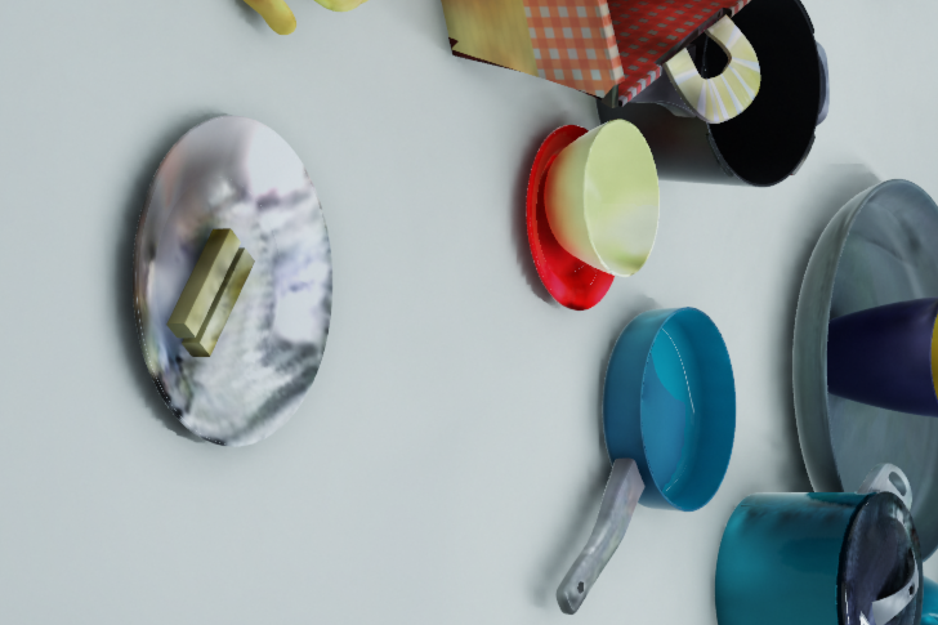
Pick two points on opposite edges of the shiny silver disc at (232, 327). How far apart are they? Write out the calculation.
Real span ≈ 14.2 cm
Endpoints: (232, 115), (232, 447)
Apparent span = 447 - 115 = 332 px
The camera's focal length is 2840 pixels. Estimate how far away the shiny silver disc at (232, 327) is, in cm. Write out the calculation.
Distance from the camera = focal length · real span / apparent span = 2840 · 14.2 / 332 = 121.5 cm
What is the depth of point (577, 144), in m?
1.460
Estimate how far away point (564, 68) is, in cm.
136.4
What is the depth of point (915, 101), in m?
1.941
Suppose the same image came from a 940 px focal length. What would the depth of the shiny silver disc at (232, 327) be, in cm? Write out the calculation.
Distance from the camera = focal length · real span / apparent span = 940 · 14.2 / 332 = 40.2 cm
